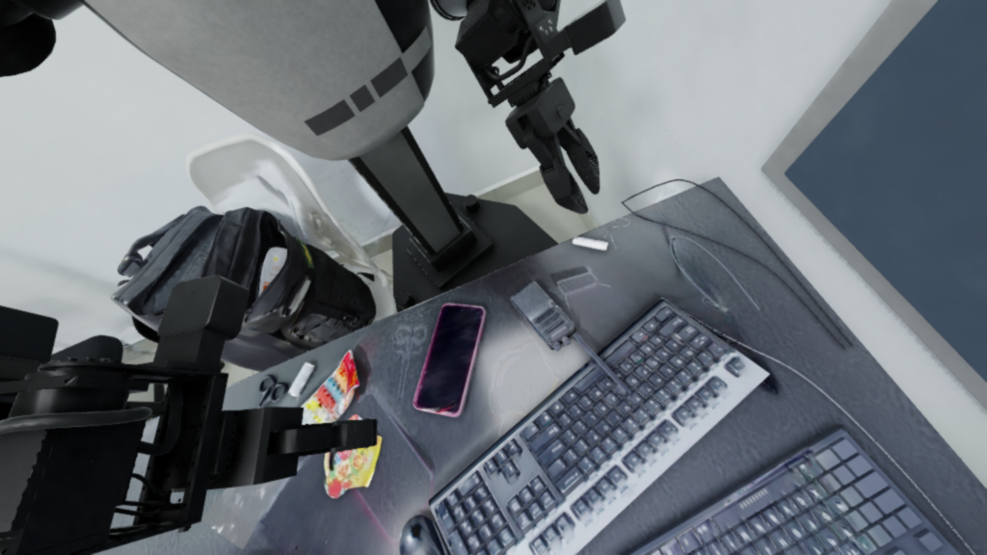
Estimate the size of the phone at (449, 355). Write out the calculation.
Actual size ≈ 17.7 cm
Edges: (436, 413), (462, 304)
Apparent size = sqrt((462 - 436)^2 + (413 - 304)^2) = 112 px
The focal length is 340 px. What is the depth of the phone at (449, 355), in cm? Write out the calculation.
Depth = focal length * actual size / apparent size = 340 * 17.7 / 112 = 53.7 cm
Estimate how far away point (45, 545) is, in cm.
15.8
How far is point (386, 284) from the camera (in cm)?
106.9
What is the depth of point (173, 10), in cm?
26.0
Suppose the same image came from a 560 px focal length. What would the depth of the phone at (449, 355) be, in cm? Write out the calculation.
Depth = focal length * actual size / apparent size = 560 * 17.7 / 112 = 88.5 cm
